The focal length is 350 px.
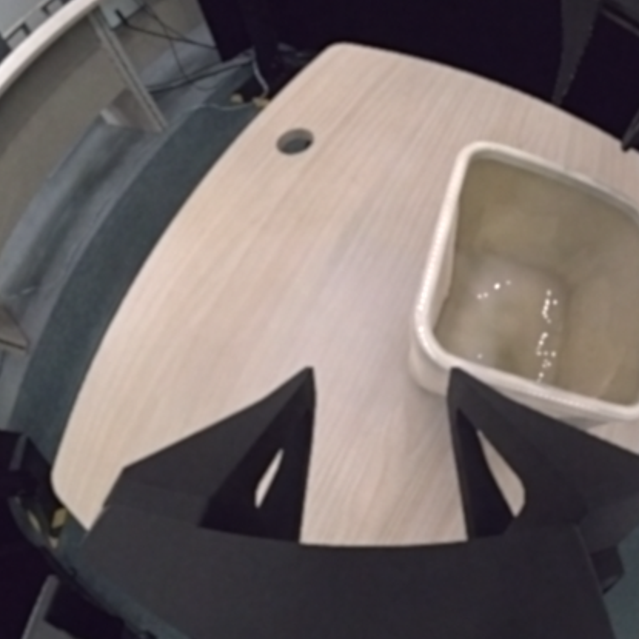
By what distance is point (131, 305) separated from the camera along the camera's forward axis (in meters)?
0.375

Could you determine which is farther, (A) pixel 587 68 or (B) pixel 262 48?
(B) pixel 262 48

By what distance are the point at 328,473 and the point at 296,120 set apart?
1.387ft

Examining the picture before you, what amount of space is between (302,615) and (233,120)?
159.0 centimetres

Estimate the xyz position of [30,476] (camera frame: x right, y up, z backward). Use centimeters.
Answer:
(-122.6, -63.9, -99.9)

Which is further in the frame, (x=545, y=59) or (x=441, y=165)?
(x=545, y=59)

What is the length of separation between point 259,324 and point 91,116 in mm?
1380

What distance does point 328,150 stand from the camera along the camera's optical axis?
0.390m

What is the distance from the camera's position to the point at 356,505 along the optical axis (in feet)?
0.907

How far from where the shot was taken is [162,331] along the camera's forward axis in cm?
35.7

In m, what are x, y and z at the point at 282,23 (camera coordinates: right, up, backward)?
(-0.240, 1.414, -1.255)

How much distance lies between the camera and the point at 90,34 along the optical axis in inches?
31.25

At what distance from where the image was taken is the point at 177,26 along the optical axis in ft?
3.569

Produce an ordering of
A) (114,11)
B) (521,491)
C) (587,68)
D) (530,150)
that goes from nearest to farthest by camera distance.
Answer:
(521,491) < (530,150) < (587,68) < (114,11)

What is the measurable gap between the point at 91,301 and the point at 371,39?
1500 millimetres

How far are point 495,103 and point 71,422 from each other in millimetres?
702

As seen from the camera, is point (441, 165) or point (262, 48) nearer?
point (441, 165)

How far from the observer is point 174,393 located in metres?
0.335

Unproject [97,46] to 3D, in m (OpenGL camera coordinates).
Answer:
(-0.902, 1.008, -0.858)

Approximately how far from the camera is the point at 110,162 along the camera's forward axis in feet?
4.589

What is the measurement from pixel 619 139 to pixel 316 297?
1.455 metres

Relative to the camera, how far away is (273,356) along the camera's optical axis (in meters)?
0.328

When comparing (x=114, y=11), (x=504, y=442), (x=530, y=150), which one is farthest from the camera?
(x=114, y=11)
